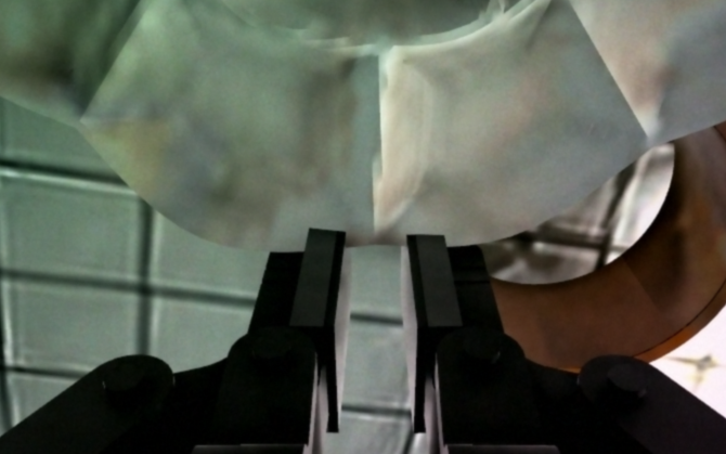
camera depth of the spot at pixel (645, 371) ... 9.4 cm
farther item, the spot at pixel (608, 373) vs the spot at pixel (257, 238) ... The spot at pixel (257, 238)
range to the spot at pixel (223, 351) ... 24.8 cm
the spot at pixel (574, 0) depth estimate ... 10.6 cm
